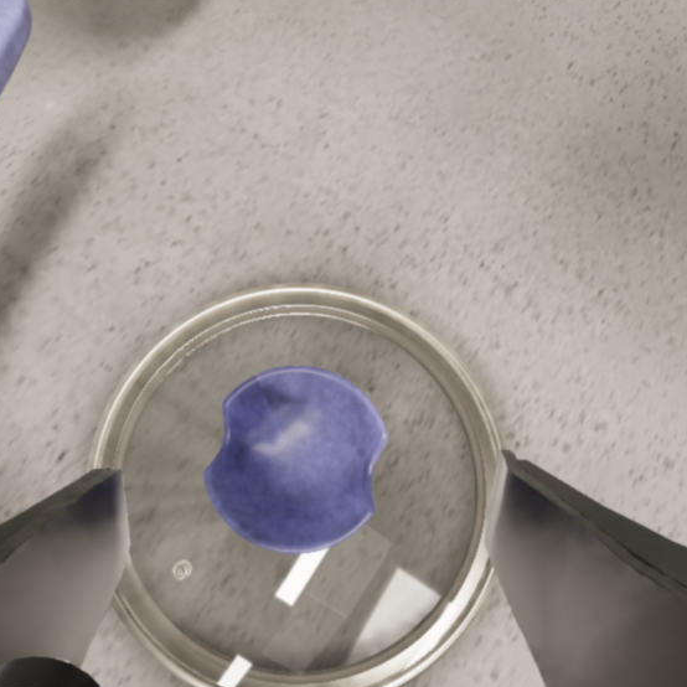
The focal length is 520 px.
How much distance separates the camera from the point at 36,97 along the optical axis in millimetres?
278

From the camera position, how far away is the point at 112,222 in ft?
0.828

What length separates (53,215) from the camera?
0.252 meters

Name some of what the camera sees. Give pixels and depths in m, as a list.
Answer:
- glass pot lid (293, 603): 0.176 m

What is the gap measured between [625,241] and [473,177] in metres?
0.079

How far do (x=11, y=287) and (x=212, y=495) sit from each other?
158 mm

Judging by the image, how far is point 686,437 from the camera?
0.231 metres

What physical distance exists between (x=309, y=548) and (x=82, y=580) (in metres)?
0.073

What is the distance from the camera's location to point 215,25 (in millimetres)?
303

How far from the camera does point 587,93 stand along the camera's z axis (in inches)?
11.79

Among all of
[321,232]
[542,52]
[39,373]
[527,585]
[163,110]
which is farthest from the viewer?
[542,52]

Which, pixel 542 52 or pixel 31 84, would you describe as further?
pixel 542 52

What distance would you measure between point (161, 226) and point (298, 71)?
0.386ft

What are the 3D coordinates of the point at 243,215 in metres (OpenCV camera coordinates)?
(-0.050, -0.062, 0.258)

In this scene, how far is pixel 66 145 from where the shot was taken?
267mm

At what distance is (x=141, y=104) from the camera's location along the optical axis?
280mm

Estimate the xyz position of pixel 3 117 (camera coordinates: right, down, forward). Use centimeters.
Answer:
(-17.9, -11.8, 27.2)

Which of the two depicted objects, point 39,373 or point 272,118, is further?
point 272,118
